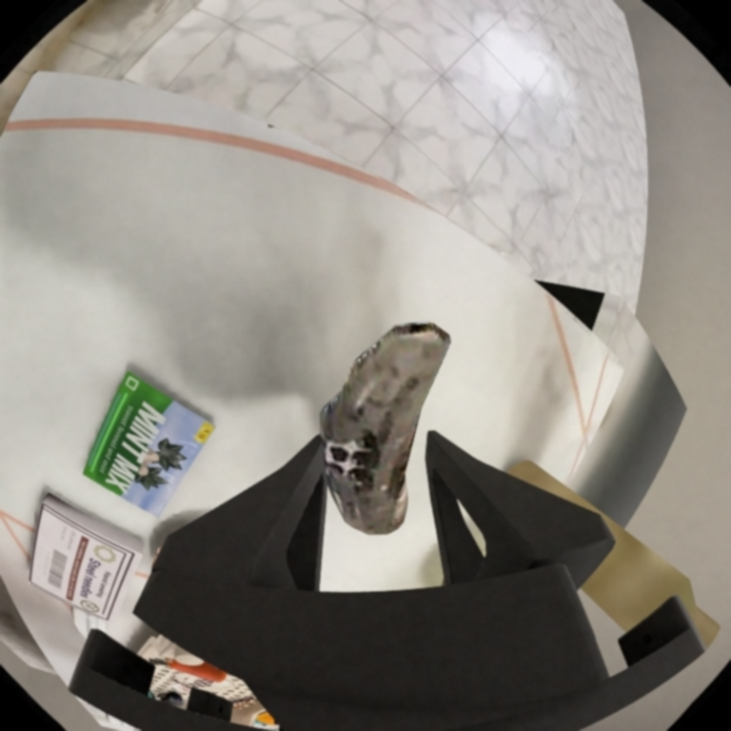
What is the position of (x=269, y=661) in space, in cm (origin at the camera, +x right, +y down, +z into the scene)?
(-1.3, 4.1, 3.1)

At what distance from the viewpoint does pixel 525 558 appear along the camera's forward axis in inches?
1.71

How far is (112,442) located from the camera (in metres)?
0.11

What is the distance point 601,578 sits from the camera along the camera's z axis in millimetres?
122

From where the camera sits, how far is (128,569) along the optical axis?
12.6 centimetres

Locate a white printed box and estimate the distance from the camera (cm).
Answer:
(106, 572), 12.1 cm

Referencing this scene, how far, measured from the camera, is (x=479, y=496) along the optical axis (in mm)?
65

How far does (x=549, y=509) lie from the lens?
2.08 inches

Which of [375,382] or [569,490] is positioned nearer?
[375,382]

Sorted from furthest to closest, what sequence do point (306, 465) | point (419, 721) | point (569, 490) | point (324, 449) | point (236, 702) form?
1. point (236, 702)
2. point (569, 490)
3. point (324, 449)
4. point (306, 465)
5. point (419, 721)

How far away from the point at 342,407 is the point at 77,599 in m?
0.23

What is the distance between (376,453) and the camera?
4.22 inches

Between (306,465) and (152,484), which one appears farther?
(152,484)

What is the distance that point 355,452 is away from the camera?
0.11 meters

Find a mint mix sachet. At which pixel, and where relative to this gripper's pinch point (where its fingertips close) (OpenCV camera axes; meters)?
[164, 444], offset (-0.090, 0.004, 0.000)

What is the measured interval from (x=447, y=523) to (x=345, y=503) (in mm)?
41

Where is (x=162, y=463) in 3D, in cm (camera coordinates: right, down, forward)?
(-9.0, 4.3, 12.3)

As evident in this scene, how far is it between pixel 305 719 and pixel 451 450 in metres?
0.08

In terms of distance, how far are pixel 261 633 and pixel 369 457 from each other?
0.249 feet
